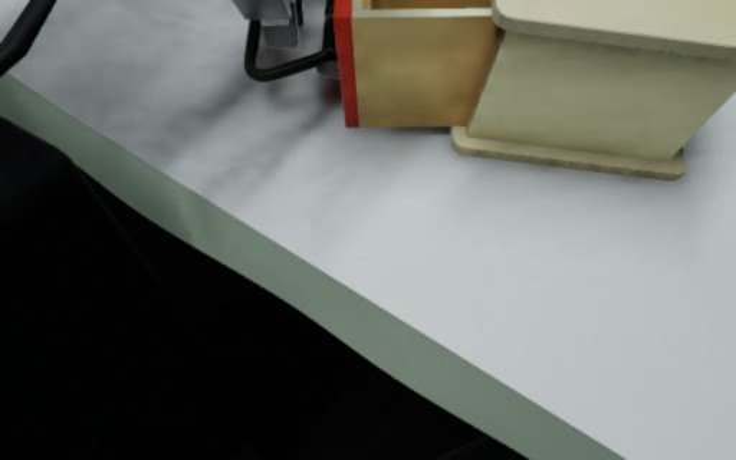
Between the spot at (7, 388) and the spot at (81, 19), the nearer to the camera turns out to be the spot at (7, 388).
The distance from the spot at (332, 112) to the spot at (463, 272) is 139mm.
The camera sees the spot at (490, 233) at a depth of 326mm.
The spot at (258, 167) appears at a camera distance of 336mm.
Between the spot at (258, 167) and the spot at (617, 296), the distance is 230mm.
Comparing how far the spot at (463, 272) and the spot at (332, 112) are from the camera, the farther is the spot at (332, 112).
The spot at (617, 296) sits 312mm from the camera.
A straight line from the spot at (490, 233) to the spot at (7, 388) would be 293mm long.
